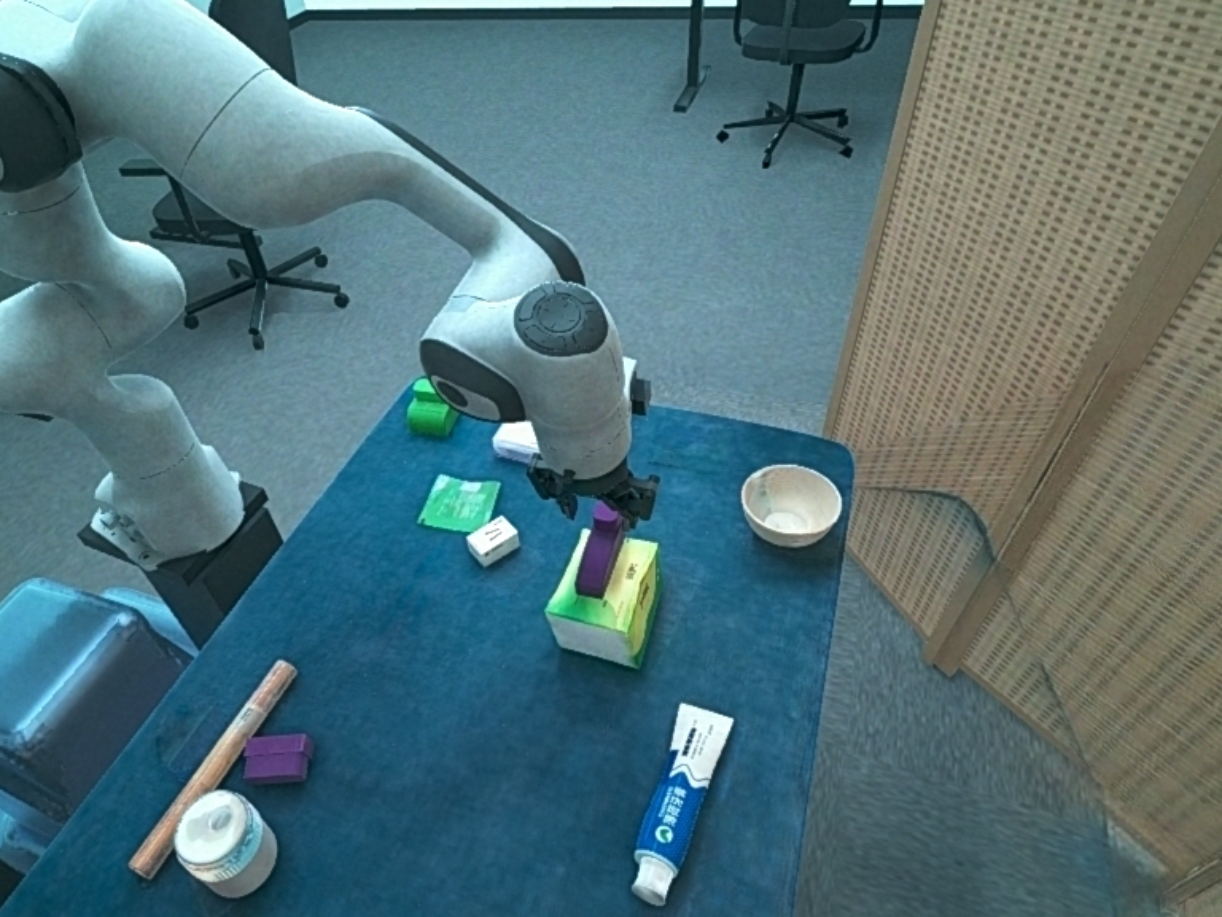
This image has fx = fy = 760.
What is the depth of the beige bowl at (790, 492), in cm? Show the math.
True span ≈ 11.9 cm
Edges: (743, 506), (841, 506)
Apparent span = 841 - 743 = 98 px
Distance = focal length × true span / apparent span = 760 × 11.9 / 98 = 92.3 cm
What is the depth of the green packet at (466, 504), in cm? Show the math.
True span ≈ 9.8 cm
Edges: (428, 498), (493, 509)
Apparent span = √((493 - 428)² + (509 - 498)²) = 66 px
Distance = focal length × true span / apparent span = 760 × 9.8 / 66 = 112.8 cm
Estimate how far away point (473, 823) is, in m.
0.758
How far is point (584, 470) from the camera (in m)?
0.677
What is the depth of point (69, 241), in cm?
71.7
